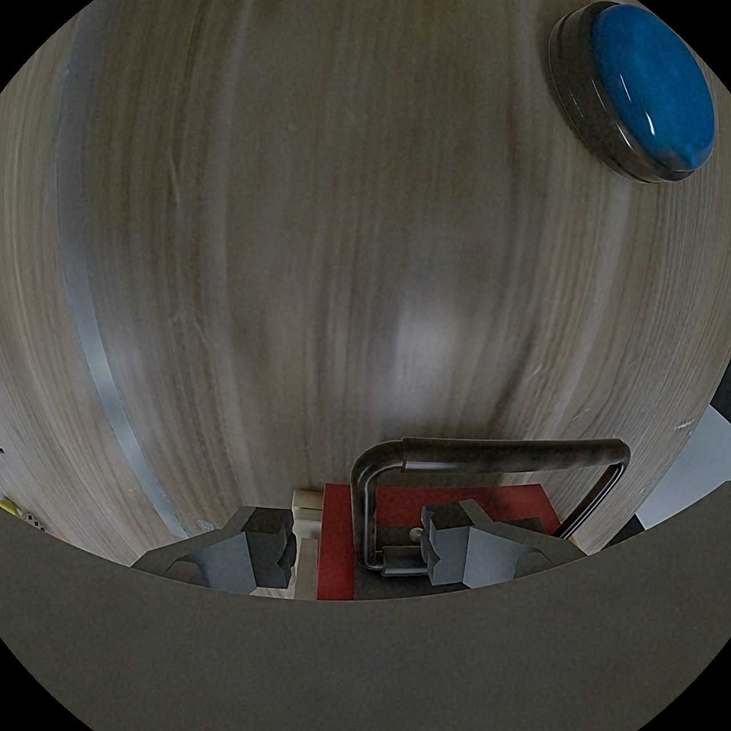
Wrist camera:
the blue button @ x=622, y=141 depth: 6 centimeters
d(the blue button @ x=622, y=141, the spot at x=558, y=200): 4 centimeters
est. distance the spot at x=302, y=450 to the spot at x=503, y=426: 11 centimeters
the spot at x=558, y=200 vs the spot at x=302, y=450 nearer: The spot at x=558, y=200
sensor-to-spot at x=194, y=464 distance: 16 centimeters
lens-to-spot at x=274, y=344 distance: 13 centimeters
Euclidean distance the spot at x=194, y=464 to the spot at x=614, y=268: 25 centimeters
